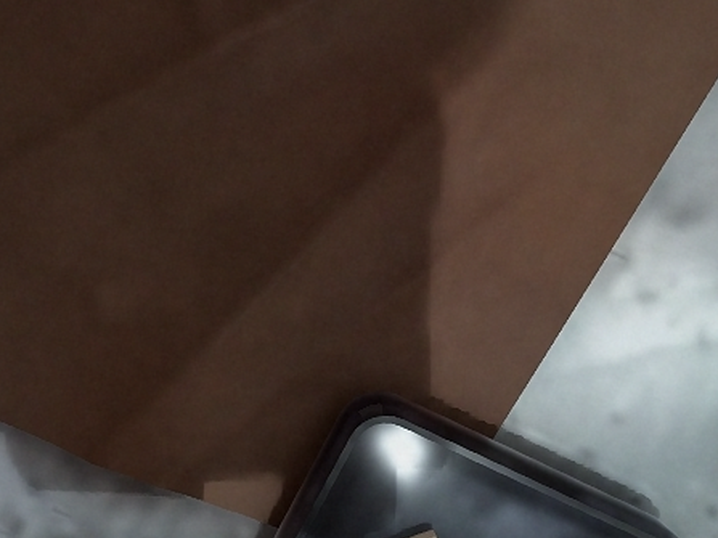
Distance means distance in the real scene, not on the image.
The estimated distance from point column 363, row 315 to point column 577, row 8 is 0.069 m.
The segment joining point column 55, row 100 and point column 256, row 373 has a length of 0.065 m.
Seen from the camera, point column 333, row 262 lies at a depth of 0.127 m.
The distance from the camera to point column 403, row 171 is 0.126 m.
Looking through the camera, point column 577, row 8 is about 0.131 m away.
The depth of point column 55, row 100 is 0.121 m.
